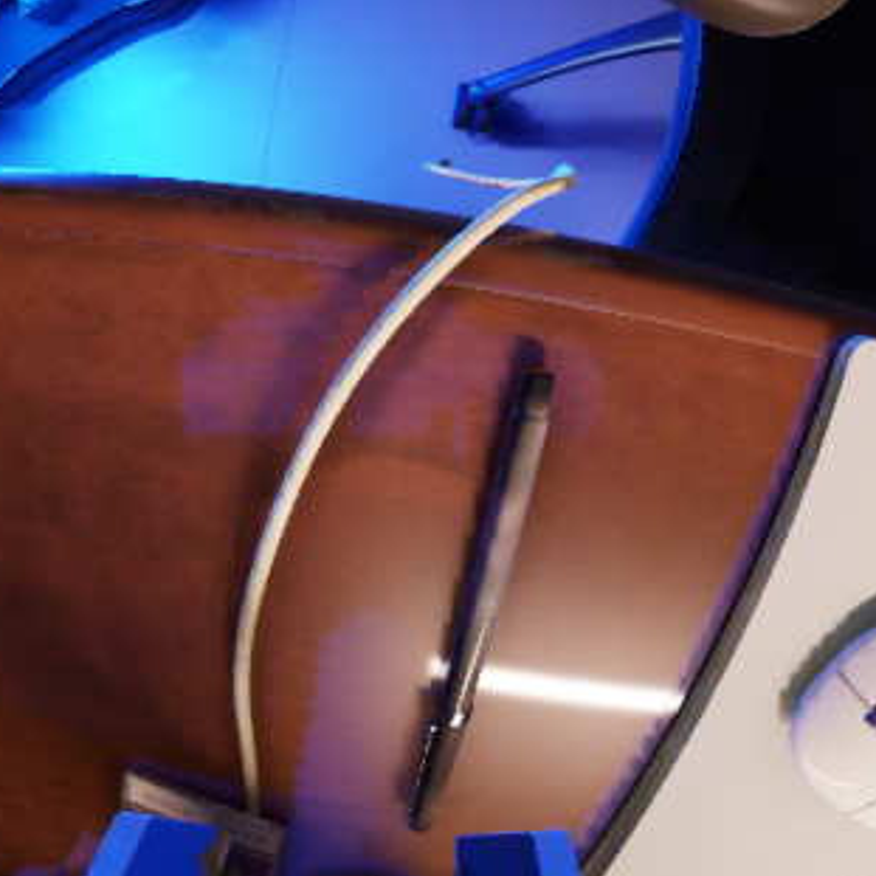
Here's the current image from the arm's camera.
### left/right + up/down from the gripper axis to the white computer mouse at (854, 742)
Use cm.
Right by 14.1 centimeters, then down by 5.2 centimeters.

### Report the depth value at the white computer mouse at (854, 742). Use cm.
15.2 centimeters.

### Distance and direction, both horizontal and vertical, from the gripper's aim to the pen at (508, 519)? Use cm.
Right by 3.2 centimeters, then up by 2.0 centimeters.

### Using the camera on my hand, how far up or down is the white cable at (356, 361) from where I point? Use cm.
Up by 5.7 centimeters.

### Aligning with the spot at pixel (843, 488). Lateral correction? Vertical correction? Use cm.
Right by 12.4 centimeters, then up by 2.4 centimeters.

